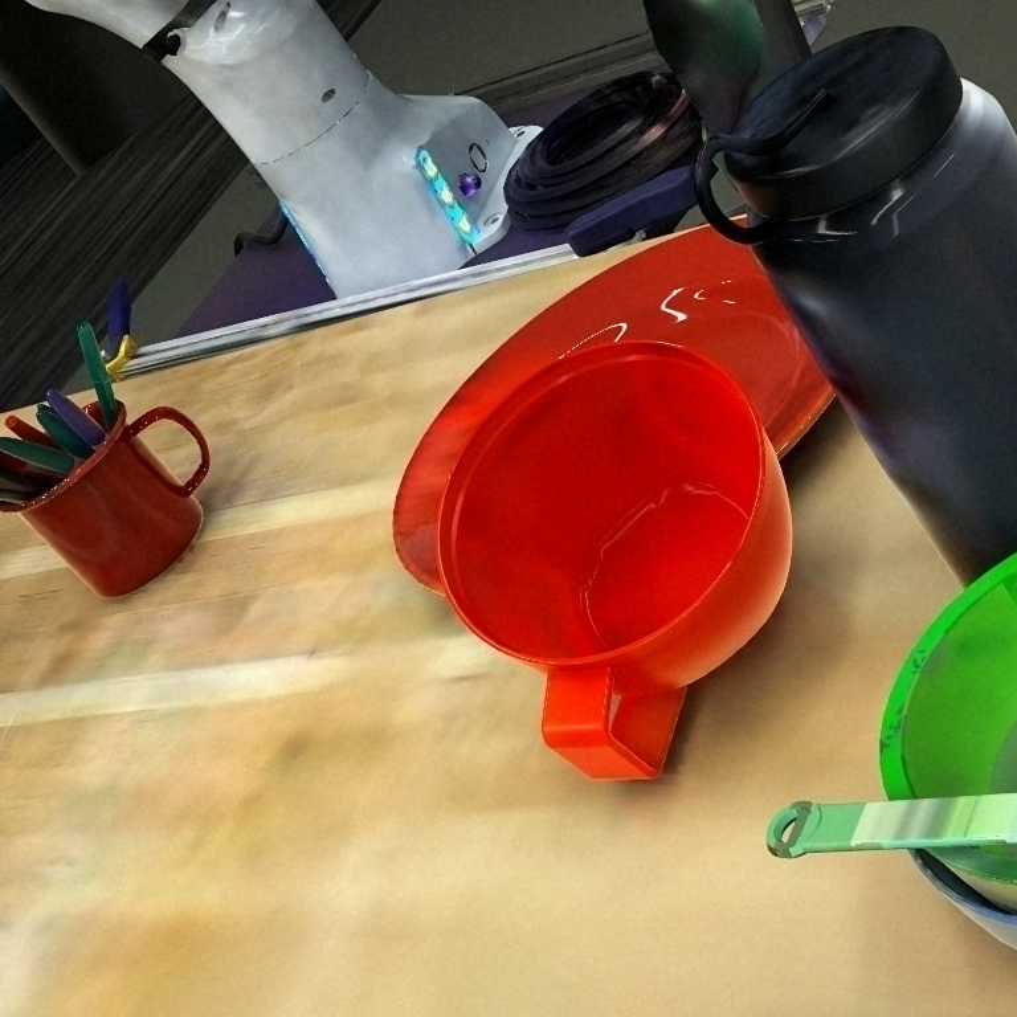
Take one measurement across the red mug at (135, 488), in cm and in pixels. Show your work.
True span ≈ 10.6 cm
Opposite edges: (59, 556), (201, 431)
Span in the image = √((201 - 59)² + (556 - 431)²) = 189 px
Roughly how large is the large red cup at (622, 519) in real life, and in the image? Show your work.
True span ≈ 13.8 cm
Opposite edges: (523, 664), (727, 370)
Span in the image = √((727 - 523)² + (664 - 370)²) = 358 px
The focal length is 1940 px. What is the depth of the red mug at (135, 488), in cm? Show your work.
Distance from the camera = focal length × true span / span in the image = 1940 × 10.6 / 189 = 108.8 cm
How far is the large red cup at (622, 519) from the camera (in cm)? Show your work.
Distance from the camera = focal length × true span / span in the image = 1940 × 13.8 / 358 = 74.8 cm
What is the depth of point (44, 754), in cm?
102.5
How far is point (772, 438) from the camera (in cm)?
83.8
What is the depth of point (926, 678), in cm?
61.2
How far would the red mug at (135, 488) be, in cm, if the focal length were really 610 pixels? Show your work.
Distance from the camera = focal length × true span / span in the image = 610 × 10.6 / 189 = 34.2 cm
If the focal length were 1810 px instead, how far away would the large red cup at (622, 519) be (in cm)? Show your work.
Distance from the camera = focal length × true span / span in the image = 1810 × 13.8 / 358 = 69.8 cm
